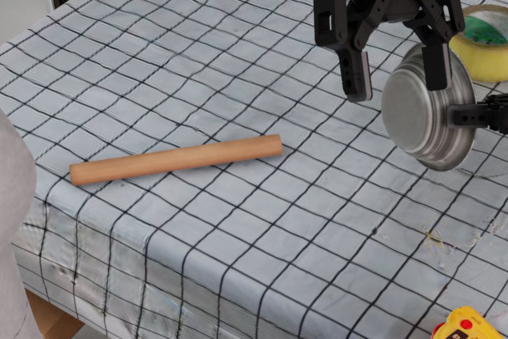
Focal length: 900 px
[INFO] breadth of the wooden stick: 24 millimeters.
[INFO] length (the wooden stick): 238 millimeters.
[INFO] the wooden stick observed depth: 1008 millimeters.
